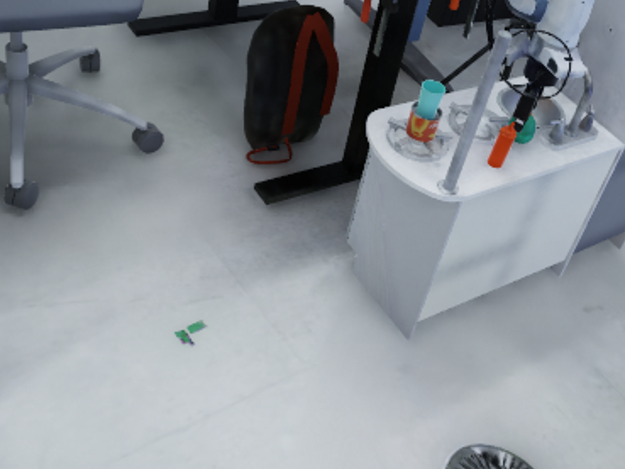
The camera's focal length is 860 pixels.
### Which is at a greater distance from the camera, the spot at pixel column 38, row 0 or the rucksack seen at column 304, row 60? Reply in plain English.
Looks like the rucksack seen at column 304, row 60.

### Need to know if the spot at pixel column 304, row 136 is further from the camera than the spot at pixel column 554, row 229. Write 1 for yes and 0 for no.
1

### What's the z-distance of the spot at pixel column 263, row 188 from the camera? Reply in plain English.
Estimated at 7.3 feet.

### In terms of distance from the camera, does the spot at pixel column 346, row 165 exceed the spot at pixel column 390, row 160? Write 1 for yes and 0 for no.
1

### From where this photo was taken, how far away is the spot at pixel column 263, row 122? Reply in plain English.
7.5 feet or so.

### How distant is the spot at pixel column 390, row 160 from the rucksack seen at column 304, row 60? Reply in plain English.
About 1.9 feet, straight-line.

